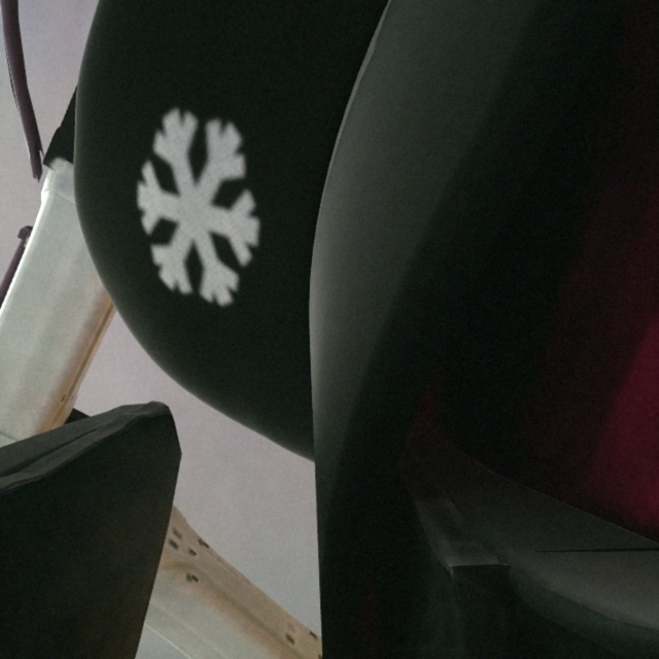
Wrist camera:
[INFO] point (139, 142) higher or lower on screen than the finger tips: higher
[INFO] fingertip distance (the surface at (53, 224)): 31.4cm
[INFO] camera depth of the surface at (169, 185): 13.7cm
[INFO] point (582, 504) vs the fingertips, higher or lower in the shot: lower
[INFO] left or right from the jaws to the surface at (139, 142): left
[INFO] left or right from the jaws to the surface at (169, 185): left
